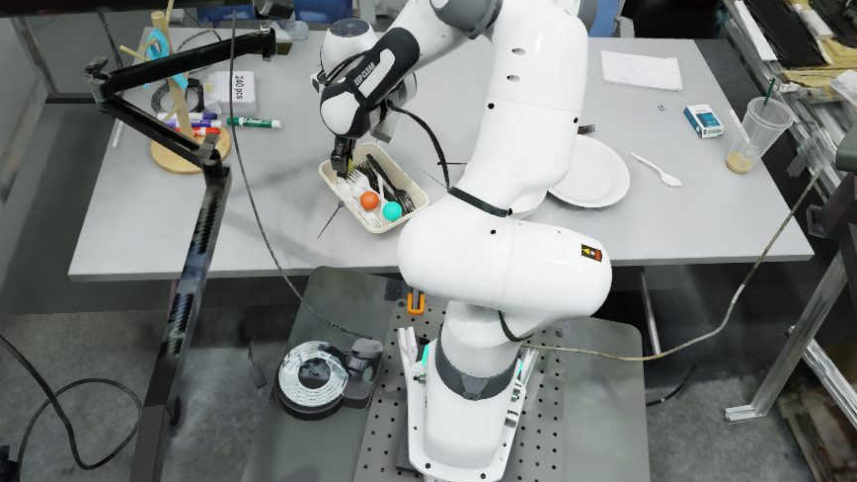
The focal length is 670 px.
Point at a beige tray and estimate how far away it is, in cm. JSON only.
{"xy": [391, 166], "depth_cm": 144.6}
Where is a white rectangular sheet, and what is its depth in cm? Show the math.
Location: (613, 73)
Endpoints: (602, 67), (681, 75)
Span in pixels = sqrt((681 - 602)^2 + (75 - 67)^2) = 79 px
Physical span: about 22.0 cm
Distance from the camera = focal length * physical span / span in pixels = 670 * 22.0 / 79 = 186.6 cm
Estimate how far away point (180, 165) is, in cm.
141.5
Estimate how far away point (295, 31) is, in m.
1.768
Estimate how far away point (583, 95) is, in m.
0.747
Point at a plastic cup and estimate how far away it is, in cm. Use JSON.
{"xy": [746, 148], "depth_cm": 154.0}
